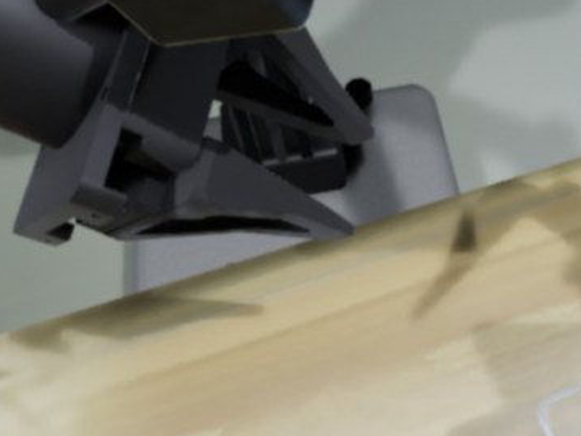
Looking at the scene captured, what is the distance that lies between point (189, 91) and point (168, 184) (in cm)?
2.9

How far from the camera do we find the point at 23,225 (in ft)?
0.813

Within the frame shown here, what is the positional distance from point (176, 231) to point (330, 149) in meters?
0.799

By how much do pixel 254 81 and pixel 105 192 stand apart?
0.331 ft

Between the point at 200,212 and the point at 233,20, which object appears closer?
the point at 233,20

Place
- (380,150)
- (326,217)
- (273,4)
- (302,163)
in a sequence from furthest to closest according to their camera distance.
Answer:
(380,150) → (302,163) → (326,217) → (273,4)

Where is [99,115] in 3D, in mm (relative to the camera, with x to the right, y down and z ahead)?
(-50, -27, 215)

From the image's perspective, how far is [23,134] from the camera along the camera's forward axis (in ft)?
0.780

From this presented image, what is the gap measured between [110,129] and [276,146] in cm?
82.2

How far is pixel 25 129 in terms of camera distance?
0.767 ft

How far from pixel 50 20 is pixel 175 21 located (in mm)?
57

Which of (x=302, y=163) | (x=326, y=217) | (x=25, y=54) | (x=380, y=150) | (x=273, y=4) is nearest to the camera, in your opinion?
(x=273, y=4)

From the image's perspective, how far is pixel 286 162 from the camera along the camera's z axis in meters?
1.065

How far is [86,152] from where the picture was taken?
0.212 meters

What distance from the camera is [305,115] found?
29.5 centimetres

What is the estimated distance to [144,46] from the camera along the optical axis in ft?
0.730

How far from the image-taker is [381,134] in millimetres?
1169

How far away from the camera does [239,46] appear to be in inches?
10.26

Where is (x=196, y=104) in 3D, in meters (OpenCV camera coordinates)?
(-0.026, -0.032, 0.227)

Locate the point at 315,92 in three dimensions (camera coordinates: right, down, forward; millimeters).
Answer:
(9, -43, 275)

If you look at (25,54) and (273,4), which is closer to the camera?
(273,4)

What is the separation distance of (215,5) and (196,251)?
3.127 feet
